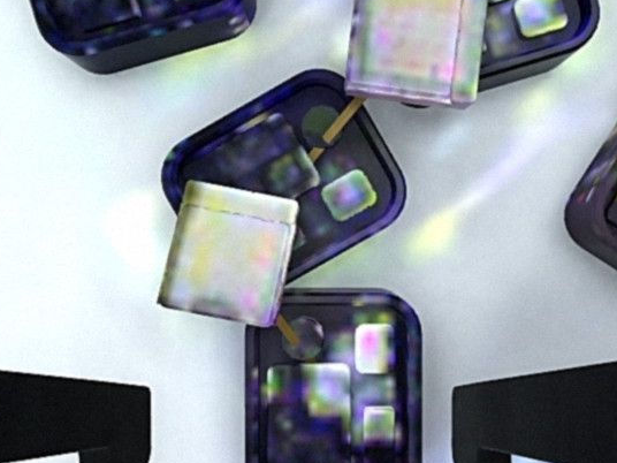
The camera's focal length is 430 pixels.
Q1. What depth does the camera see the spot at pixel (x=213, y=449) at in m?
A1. 0.109

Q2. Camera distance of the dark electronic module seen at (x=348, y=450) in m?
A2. 0.095

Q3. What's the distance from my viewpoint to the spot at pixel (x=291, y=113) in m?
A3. 0.101

